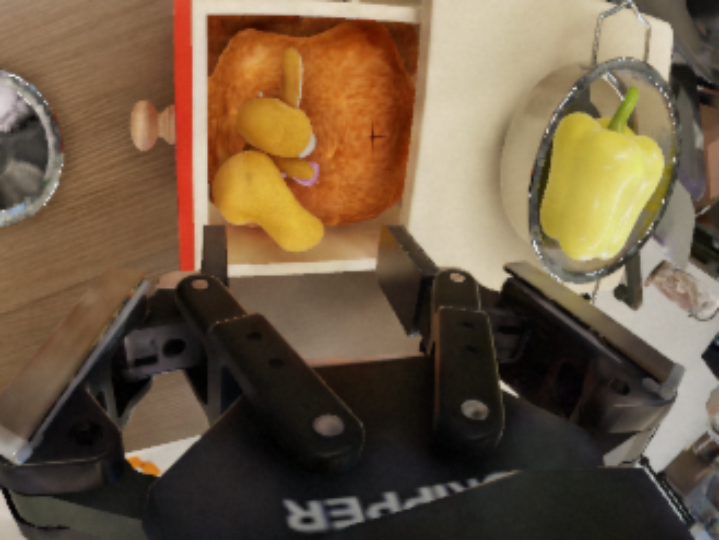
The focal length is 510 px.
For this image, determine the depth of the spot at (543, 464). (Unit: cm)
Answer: About 8.3 centimetres.
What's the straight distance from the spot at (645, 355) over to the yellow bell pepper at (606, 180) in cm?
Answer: About 10.1 centimetres.
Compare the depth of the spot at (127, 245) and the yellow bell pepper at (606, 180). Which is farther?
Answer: The spot at (127, 245).
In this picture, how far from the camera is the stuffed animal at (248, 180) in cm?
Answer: About 19.4 centimetres.
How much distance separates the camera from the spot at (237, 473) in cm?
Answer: About 7.5 centimetres.
